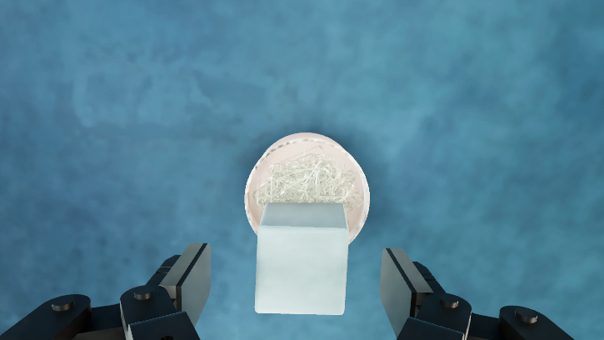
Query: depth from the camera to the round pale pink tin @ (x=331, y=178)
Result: 184 mm
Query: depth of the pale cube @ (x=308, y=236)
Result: 152 mm
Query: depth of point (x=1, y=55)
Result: 207 mm
